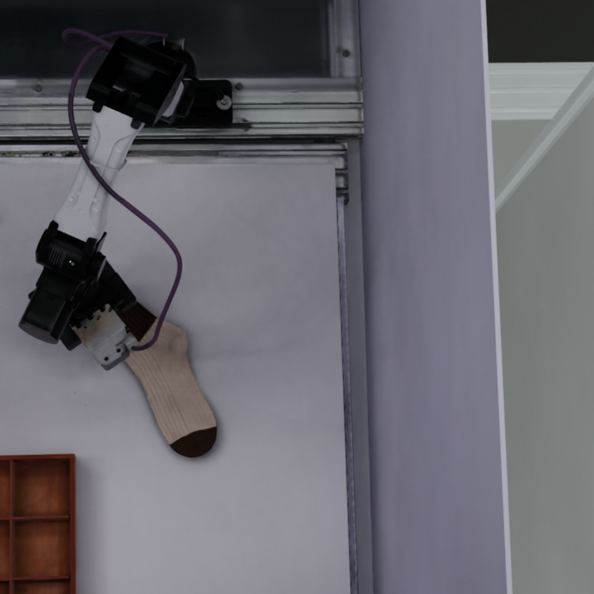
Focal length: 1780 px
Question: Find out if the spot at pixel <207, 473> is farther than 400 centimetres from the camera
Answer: nope

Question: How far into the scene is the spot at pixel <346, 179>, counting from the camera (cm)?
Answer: 268

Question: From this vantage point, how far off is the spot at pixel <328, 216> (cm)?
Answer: 265

